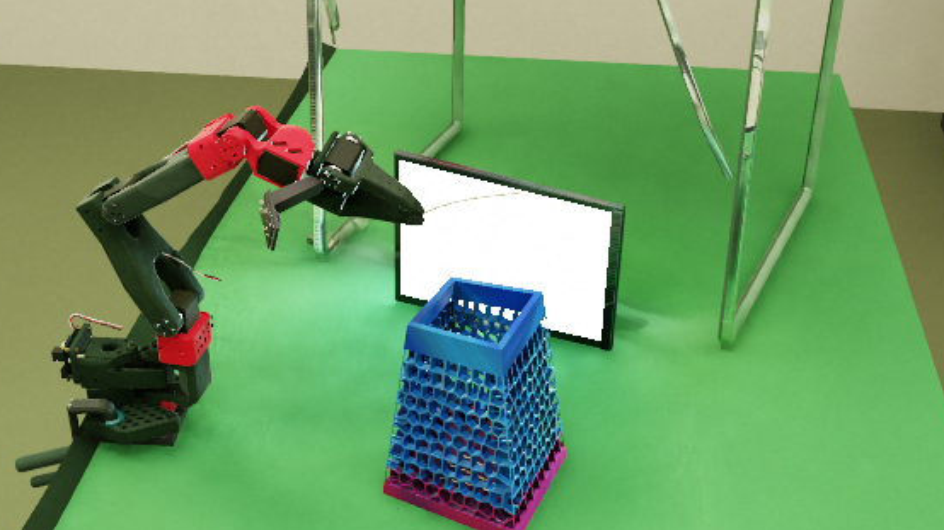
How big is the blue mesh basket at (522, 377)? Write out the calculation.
Physical size ≈ 21.5 cm
Edge pixels: (466, 524), (501, 284)
Size in the image = √((501 - 466)² + (524 - 284)²) = 243 px
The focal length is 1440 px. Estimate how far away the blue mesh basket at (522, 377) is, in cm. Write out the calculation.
Depth = focal length × physical size / size in the image = 1440 × 21.5 / 243 = 127.4 cm
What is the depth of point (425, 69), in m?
2.08
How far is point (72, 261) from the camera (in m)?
2.98
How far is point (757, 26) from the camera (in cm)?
135.2
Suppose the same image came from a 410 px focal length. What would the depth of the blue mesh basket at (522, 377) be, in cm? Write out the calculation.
Depth = focal length × physical size / size in the image = 410 × 21.5 / 243 = 36.3 cm
